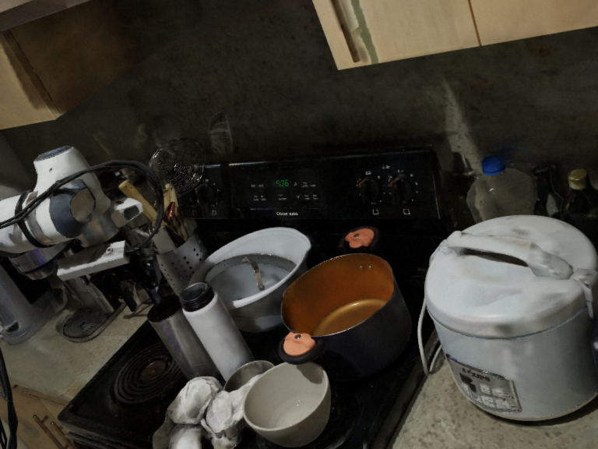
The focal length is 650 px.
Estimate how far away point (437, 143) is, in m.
1.33
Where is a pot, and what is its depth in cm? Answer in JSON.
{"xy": [367, 327], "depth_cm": 112.6}
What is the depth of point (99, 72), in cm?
154.6
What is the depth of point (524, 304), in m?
0.92
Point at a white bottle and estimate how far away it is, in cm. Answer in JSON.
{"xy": [204, 321], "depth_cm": 124.1}
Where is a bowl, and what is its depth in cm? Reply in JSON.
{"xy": [291, 405], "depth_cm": 117.9}
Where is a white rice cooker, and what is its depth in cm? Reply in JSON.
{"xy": [535, 305], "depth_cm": 91.1}
